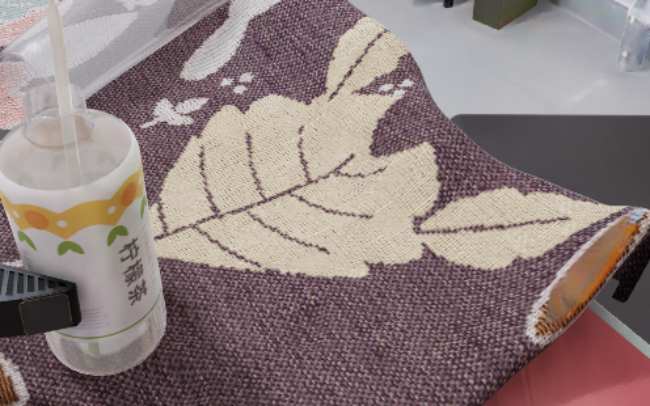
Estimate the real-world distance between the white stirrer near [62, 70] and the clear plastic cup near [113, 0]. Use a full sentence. Going straight from the white stirrer near [62, 70] to the clear plastic cup near [113, 0] covers 275 mm.
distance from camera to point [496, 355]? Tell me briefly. Point [496, 355] is at a depth of 439 mm.
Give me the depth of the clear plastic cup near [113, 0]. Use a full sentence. The distance between the camera and the clear plastic cup near [113, 0] comes out to 630 mm.
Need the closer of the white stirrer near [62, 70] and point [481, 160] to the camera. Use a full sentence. Of the white stirrer near [62, 70] and point [481, 160], the camera is closer to the white stirrer near [62, 70].
